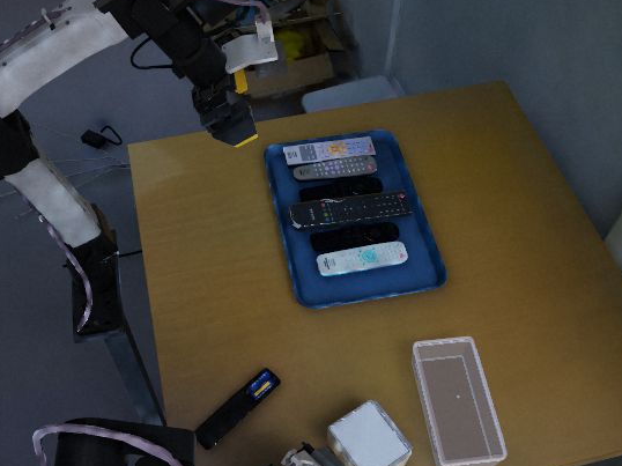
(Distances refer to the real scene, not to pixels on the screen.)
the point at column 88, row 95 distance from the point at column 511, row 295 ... 73.4 inches
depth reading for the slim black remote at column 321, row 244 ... 48.2 inches
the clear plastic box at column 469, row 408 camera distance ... 39.9 inches
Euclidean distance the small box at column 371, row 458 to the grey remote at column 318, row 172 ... 21.6 inches
